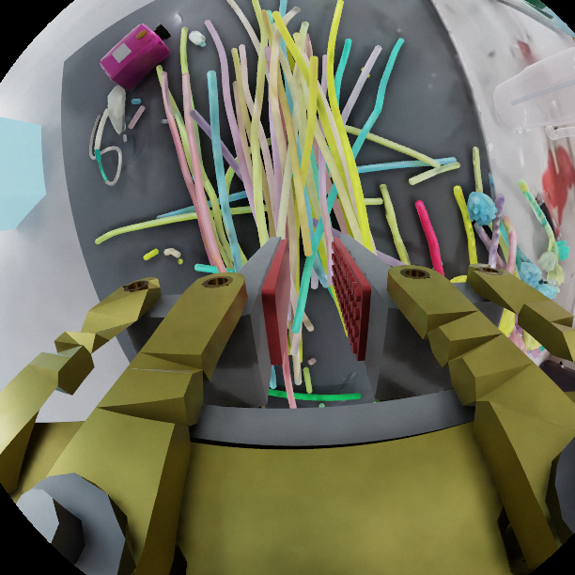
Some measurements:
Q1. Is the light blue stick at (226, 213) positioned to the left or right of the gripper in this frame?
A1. left

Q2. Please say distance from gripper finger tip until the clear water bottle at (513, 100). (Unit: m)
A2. approx. 0.281 metres

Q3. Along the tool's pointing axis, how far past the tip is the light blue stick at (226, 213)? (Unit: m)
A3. approx. 0.097 metres

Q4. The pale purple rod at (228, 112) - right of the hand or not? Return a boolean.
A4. false

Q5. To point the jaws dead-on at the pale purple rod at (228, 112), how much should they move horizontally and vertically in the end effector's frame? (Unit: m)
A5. left: 0.068 metres; up: 0.105 metres

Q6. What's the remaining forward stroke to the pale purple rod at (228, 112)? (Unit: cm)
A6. approx. 11.9 centimetres

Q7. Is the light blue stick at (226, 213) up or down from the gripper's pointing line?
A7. up

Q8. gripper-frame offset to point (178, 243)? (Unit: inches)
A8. left: 4.8 inches; down: 0.5 inches; forward: 4.5 inches

